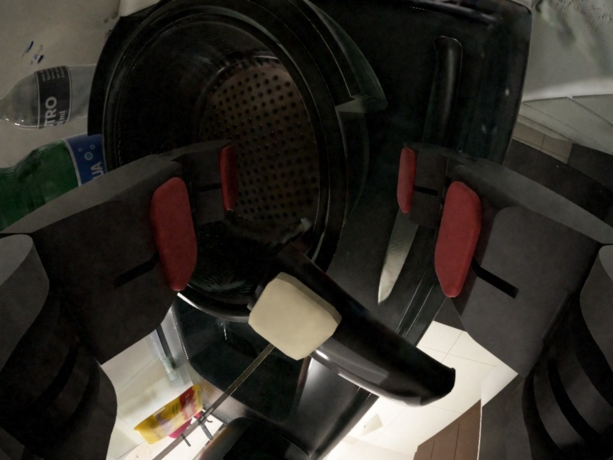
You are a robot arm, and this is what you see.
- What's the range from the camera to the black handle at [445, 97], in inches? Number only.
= 6.1
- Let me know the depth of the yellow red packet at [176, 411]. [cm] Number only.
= 55.5
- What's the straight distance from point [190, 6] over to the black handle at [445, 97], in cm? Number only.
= 17.2
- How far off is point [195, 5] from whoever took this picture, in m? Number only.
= 0.102
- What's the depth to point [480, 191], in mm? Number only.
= 62
